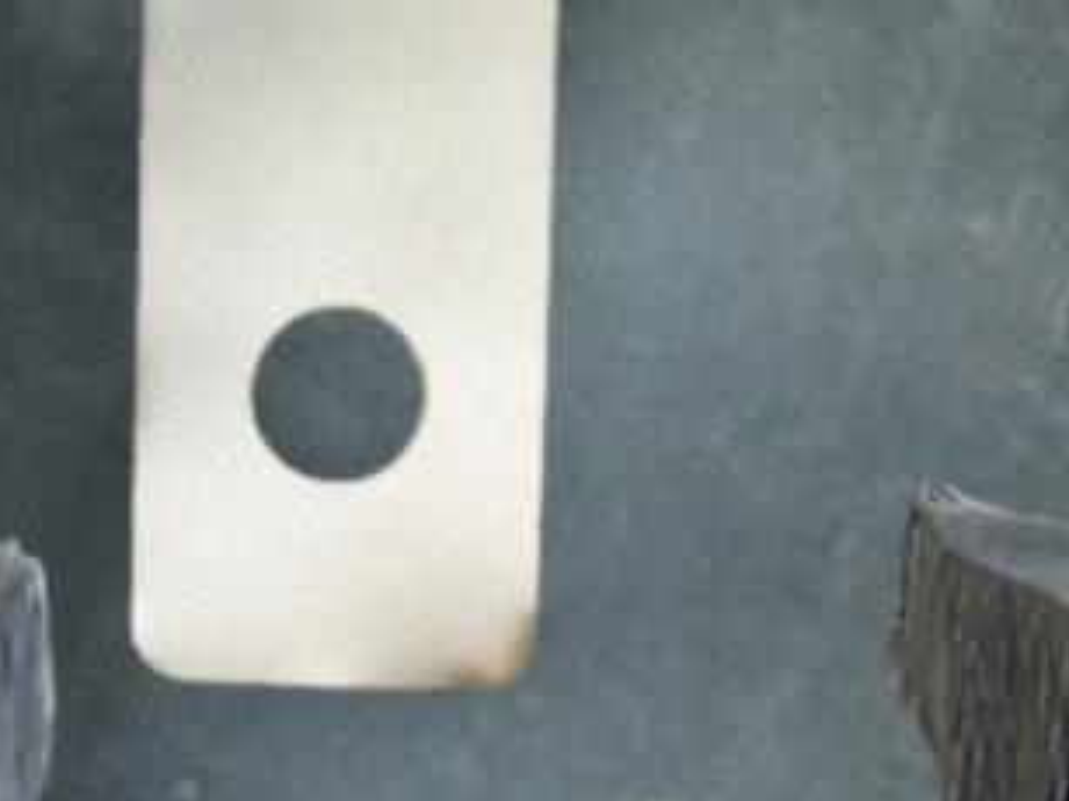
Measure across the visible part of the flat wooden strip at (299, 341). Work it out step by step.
True span ≈ 3.0 cm
Endpoints: (136, 337), (545, 347)
Span in pixels = √((545 - 136)² + (347 - 337)²) = 409 px
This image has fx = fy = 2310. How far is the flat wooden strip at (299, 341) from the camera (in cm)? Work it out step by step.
Distance = focal length × true span / span in pixels = 2310 × 3.0 / 409 = 16.9 cm
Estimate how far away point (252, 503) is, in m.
0.170
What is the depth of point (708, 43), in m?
0.240
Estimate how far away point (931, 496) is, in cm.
13.9
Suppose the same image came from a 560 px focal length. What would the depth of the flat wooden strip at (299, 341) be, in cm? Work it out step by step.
Distance = focal length × true span / span in pixels = 560 × 3.0 / 409 = 4.1 cm
